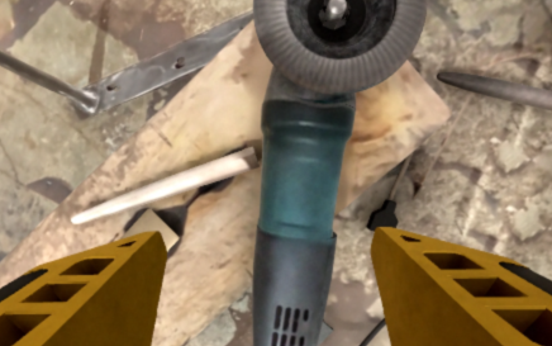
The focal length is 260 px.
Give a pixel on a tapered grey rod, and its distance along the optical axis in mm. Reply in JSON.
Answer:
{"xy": [547, 96], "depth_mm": 356}

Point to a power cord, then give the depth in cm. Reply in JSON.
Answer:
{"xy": [381, 326], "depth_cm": 36.3}

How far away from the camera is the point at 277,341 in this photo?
182mm

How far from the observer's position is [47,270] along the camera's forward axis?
65 millimetres

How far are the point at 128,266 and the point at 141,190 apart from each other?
0.535ft

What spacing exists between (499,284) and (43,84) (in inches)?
16.85

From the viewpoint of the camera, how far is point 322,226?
0.18 metres

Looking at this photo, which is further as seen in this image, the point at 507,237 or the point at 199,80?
the point at 507,237

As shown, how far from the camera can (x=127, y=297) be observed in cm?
6.9

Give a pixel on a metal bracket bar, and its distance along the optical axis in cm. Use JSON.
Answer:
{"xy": [100, 102], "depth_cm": 37.5}

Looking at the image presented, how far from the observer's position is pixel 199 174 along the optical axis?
0.22 m

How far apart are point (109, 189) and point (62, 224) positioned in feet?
0.19

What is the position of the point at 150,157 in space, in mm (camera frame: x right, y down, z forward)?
(-116, -14, 231)

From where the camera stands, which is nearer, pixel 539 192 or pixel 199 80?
pixel 199 80

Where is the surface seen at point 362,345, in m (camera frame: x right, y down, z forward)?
(0.116, 0.233, 0.350)

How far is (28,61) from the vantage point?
14.92 inches

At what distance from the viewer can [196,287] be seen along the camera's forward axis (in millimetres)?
230

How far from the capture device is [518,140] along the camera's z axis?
0.38 m

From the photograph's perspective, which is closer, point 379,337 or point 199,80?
point 199,80

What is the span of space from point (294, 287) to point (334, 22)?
0.17 metres

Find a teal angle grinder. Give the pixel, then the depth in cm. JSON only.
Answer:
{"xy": [296, 288], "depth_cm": 17.7}
